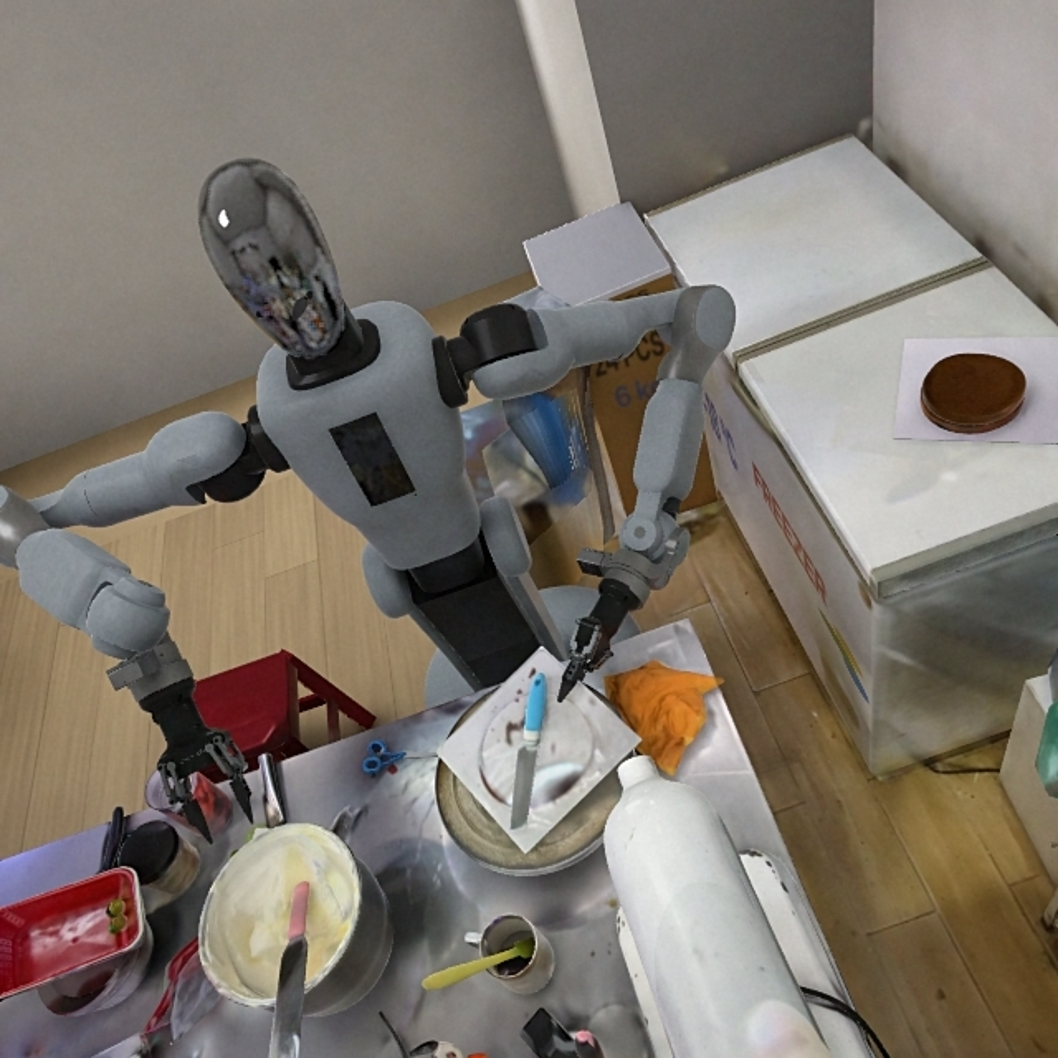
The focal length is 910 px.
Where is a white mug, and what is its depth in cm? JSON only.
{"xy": [506, 924], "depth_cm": 122.6}
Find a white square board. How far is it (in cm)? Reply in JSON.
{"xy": [576, 756], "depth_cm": 124.9}
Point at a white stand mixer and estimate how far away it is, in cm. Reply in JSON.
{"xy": [752, 936], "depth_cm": 82.0}
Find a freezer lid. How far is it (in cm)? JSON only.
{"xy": [782, 250], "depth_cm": 197.6}
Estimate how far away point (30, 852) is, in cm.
159.0
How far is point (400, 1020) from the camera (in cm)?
124.7
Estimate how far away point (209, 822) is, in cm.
147.9
